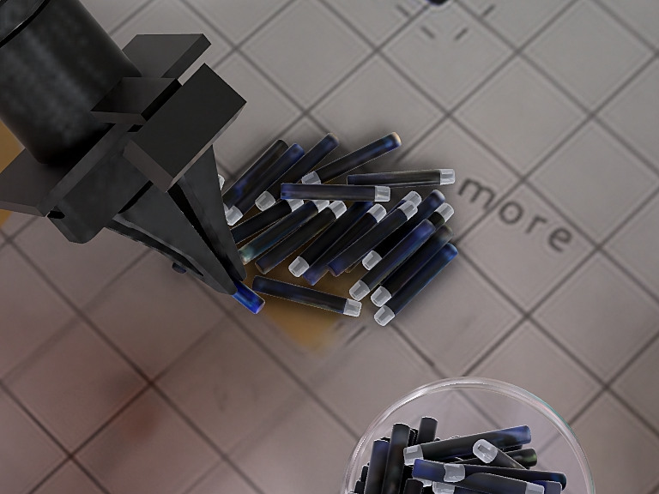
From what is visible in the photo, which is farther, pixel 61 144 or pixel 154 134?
pixel 61 144

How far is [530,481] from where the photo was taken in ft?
2.621

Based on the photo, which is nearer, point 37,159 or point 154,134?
point 154,134

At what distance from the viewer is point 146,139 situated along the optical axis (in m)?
0.769

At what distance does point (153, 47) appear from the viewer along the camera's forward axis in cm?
87.6

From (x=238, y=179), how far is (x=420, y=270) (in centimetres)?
9.6

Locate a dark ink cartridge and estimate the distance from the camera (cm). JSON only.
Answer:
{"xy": [284, 223], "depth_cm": 95.7}

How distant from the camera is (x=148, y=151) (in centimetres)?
76.8

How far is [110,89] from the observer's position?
0.835 m

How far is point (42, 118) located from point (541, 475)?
24.5 centimetres

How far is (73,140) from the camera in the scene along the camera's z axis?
83.5 cm

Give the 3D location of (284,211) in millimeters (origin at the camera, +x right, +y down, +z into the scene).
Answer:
(-21, -17, 961)

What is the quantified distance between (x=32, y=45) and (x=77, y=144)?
4.6 cm

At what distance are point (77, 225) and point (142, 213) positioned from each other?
1.08 inches

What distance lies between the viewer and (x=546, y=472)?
80.3cm

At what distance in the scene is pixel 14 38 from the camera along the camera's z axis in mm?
814

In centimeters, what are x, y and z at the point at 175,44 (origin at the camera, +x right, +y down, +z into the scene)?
(-6.5, -8.5, 86.1)

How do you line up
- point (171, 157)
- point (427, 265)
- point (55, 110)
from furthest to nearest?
point (427, 265) → point (55, 110) → point (171, 157)
